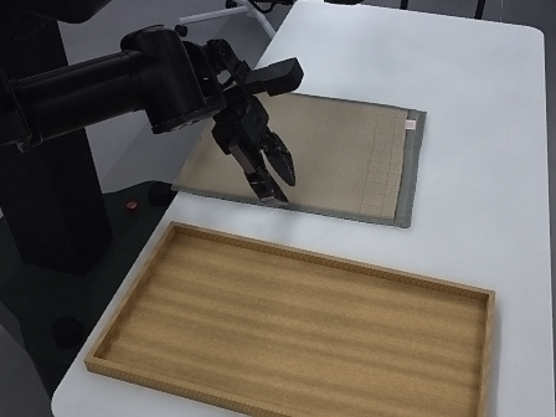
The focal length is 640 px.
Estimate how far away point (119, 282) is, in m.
1.539
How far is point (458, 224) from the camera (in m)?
1.031
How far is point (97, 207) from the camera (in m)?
1.541
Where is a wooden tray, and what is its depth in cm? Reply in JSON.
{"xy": [458, 291], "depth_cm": 90.5}
